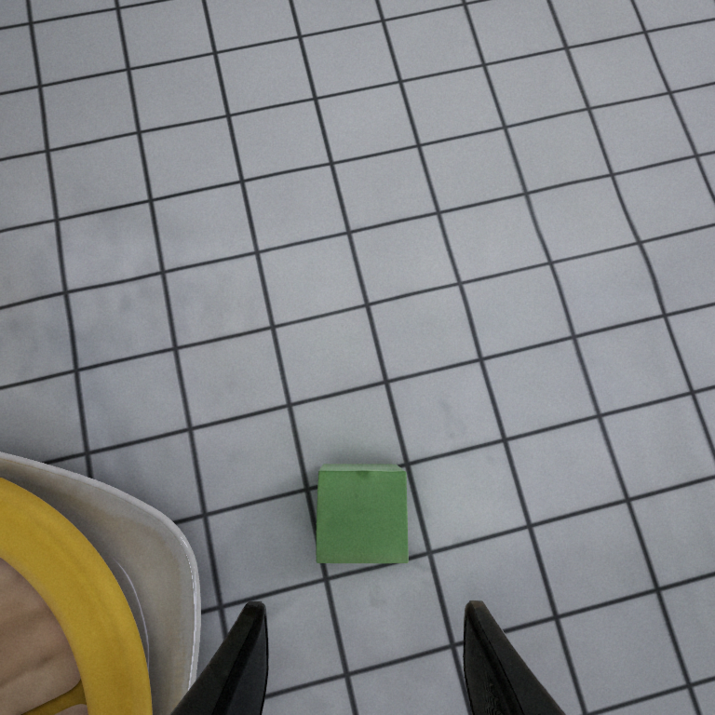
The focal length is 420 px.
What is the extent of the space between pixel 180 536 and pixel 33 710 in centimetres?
7.1

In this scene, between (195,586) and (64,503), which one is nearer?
(195,586)

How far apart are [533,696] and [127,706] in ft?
0.477

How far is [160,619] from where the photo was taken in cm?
17.2

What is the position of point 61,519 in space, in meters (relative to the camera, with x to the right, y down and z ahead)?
(-0.122, 0.067, 0.172)

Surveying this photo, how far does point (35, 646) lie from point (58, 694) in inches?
0.73

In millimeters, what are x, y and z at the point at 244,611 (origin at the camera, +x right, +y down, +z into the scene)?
(-31, 70, 115)

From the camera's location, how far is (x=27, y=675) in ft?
0.481

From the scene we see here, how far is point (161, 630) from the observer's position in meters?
0.172

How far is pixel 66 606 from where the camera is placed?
6.02 inches

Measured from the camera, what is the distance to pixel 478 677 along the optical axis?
0.351 feet

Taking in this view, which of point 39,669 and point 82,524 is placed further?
point 82,524

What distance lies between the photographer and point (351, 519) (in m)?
0.156

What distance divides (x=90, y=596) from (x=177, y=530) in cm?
3.8

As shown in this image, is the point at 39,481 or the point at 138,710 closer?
the point at 138,710

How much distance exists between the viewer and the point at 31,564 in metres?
0.154

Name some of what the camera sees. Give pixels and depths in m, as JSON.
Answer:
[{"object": "green cube block", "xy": [370, 502], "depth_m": 0.157}]

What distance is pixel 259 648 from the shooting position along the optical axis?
0.365 ft
